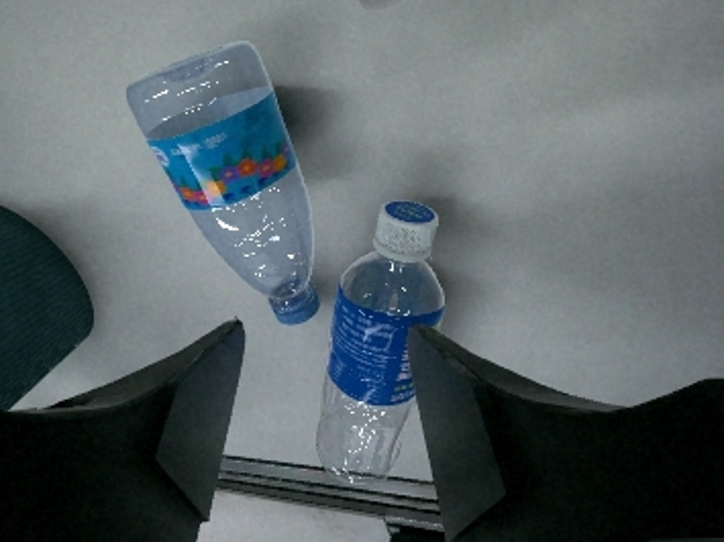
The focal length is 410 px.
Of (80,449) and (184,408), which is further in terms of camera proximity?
(184,408)

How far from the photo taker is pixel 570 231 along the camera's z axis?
0.23 metres

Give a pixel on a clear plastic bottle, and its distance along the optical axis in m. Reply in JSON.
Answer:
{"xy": [368, 457], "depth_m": 0.274}

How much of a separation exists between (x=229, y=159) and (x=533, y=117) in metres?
0.15

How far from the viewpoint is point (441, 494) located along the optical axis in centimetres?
11.7

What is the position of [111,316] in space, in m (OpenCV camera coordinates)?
(-0.244, 0.045, 0.378)

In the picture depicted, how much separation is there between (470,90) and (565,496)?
0.19 meters

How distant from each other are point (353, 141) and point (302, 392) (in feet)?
0.74

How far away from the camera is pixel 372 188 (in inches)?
9.49

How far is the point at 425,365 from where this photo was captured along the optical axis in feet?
0.42

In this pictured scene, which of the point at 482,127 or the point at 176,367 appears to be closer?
the point at 176,367

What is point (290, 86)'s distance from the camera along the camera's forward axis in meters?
0.22

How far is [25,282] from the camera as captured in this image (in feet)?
1.02

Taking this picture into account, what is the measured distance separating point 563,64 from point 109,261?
1.161 feet

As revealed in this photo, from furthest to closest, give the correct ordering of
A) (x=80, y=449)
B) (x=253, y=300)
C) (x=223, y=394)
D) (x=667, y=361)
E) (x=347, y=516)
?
(x=347, y=516) > (x=253, y=300) > (x=667, y=361) > (x=223, y=394) > (x=80, y=449)

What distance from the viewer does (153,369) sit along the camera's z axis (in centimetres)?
9.1

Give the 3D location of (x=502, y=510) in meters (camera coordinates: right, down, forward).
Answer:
(0.028, 0.048, 0.084)

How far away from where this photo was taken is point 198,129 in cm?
17.2
